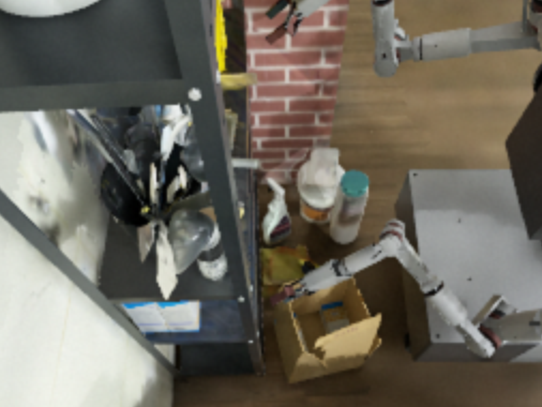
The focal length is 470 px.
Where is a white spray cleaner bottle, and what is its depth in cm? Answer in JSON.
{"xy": [279, 228], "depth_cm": 168.0}
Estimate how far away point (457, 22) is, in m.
2.31
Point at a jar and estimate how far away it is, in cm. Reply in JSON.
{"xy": [350, 206], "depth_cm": 155.5}
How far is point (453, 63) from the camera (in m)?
2.19
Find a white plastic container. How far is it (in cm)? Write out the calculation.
Pixel: (320, 189)
Endpoints: (308, 220), (327, 148)
Size in pixels = sqrt((327 - 308)^2 + (220 - 148)^2) = 74 px
Real size: about 27.3 cm
Depth = focal length * real size / size in pixels = 470 * 27.3 / 74 = 173.4 cm
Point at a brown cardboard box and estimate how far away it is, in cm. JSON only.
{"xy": [328, 356], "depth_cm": 137.0}
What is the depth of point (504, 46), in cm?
115.7
